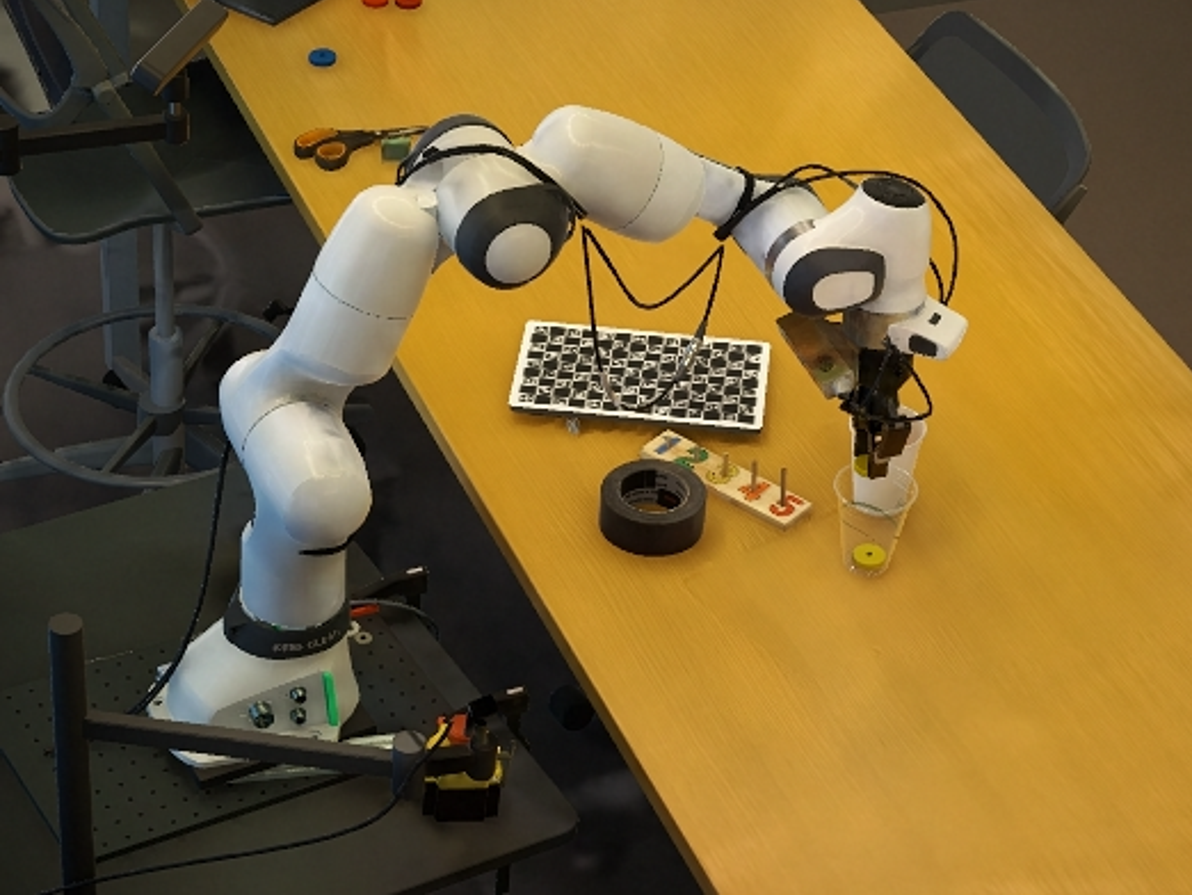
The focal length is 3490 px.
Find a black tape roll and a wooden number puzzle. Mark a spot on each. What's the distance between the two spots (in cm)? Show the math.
Black tape roll: at (615, 496), depth ≈ 392.9 cm
Wooden number puzzle: at (756, 496), depth ≈ 400.8 cm
Gap in the image plane ≈ 16.0 cm
Depth gap = 400.8 - 392.9 = 7.9 cm
Straight-line distance = sqrt(gap in the image plane^2 + depth gap^2) = sqrt(16.0^2 + 7.9^2) = 17.8 cm
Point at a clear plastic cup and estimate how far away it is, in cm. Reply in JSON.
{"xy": [891, 501], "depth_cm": 392.4}
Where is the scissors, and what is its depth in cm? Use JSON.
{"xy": [357, 140], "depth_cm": 458.2}
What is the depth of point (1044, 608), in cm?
389.3
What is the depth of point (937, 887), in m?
3.515
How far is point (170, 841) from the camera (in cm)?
359.9
